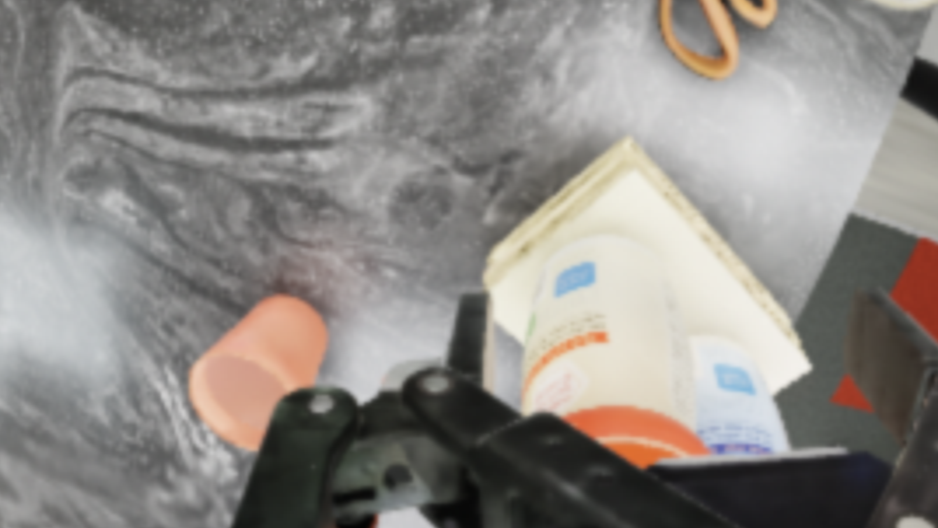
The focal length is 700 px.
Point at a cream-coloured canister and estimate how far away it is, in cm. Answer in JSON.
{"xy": [628, 312], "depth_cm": 27.5}
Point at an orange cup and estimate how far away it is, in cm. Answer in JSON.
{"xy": [278, 365], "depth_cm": 37.5}
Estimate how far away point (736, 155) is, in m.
0.382
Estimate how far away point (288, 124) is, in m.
0.387
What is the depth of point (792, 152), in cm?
37.8
